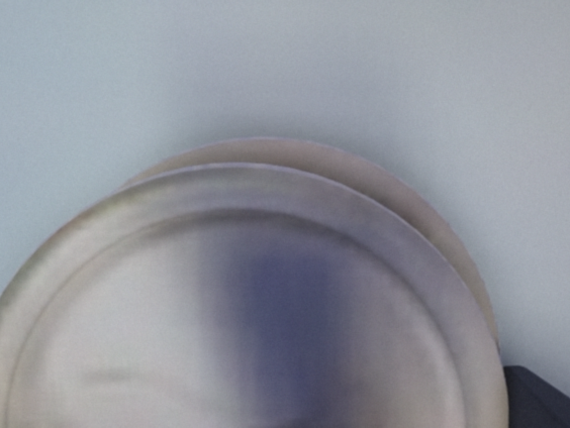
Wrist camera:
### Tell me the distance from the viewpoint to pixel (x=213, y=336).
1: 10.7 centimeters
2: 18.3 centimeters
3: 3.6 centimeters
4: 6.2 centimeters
1: 10.7 centimeters

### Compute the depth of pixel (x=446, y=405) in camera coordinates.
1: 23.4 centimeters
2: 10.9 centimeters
2: 10.9 centimeters

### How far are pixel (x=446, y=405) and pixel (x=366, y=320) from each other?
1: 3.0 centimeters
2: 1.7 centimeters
2: 1.7 centimeters

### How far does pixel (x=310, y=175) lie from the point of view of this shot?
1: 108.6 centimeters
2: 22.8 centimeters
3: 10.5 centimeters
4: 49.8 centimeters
3: 10.5 centimeters

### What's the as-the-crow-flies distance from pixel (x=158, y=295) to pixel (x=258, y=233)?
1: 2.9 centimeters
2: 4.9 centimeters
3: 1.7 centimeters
3: 1.7 centimeters

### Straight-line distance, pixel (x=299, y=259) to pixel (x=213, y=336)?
1.6 centimeters

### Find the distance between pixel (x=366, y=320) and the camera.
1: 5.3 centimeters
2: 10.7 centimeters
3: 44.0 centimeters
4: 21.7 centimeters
2: 10.7 centimeters

